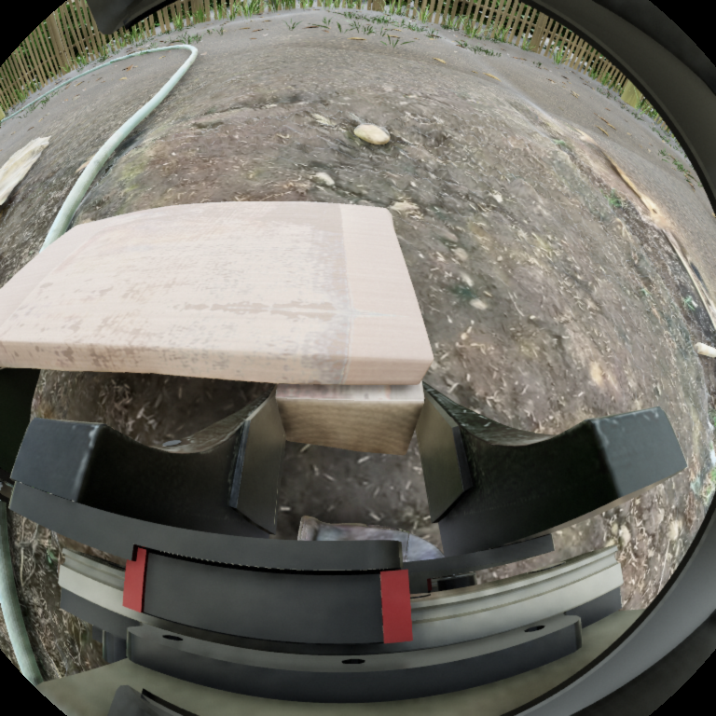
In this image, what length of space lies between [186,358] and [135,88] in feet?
3.86

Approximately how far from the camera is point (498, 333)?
0.898 feet

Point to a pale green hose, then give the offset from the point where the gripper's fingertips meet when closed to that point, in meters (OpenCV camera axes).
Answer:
[138,117], offset (-0.435, -0.493, 0.253)

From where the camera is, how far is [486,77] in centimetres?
75.6

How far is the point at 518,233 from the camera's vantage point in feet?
1.10

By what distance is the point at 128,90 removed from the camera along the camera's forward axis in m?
0.57

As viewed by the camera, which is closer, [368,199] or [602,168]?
[368,199]

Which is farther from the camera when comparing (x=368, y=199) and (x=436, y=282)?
(x=368, y=199)

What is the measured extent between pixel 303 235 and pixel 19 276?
22.5 centimetres

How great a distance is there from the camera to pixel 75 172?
0.37 m

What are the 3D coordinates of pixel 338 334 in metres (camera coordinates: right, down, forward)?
(-0.007, -0.009, 0.118)

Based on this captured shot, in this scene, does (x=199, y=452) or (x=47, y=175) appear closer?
(x=199, y=452)

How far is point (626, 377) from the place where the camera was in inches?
10.63

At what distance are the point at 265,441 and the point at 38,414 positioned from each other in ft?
0.99

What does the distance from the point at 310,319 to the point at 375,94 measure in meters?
0.64

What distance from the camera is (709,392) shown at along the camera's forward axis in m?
0.35

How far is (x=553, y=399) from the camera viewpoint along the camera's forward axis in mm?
247

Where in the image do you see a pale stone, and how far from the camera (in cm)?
(377, 134), 38.0 cm

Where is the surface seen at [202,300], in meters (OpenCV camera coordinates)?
(-0.067, -0.025, 0.125)
